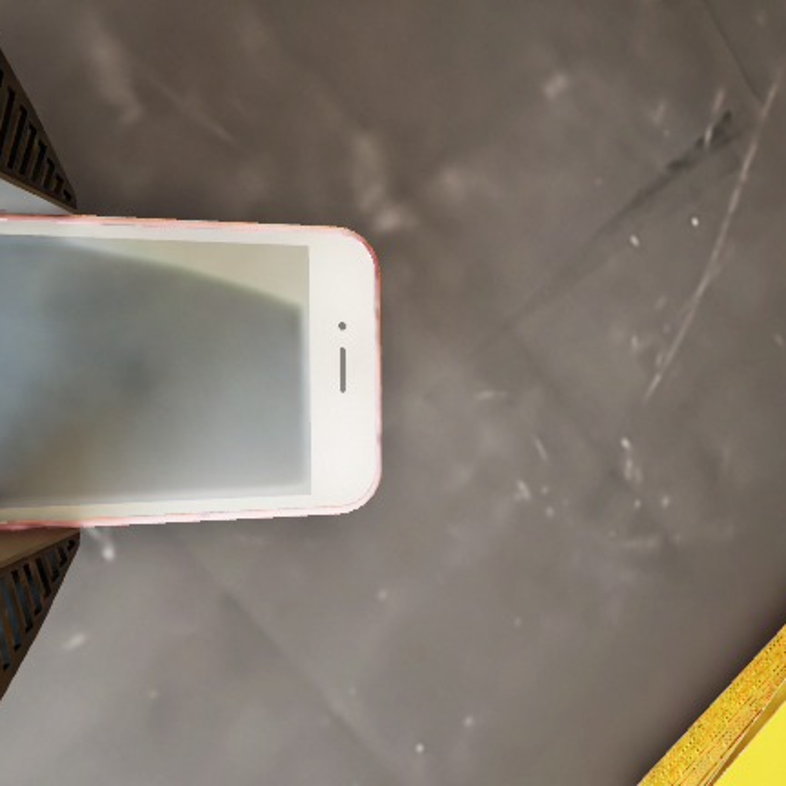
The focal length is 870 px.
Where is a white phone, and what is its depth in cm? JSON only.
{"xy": [8, 339], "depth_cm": 18.7}
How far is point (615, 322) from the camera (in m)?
0.273
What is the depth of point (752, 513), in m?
0.290
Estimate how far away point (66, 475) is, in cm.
19.0
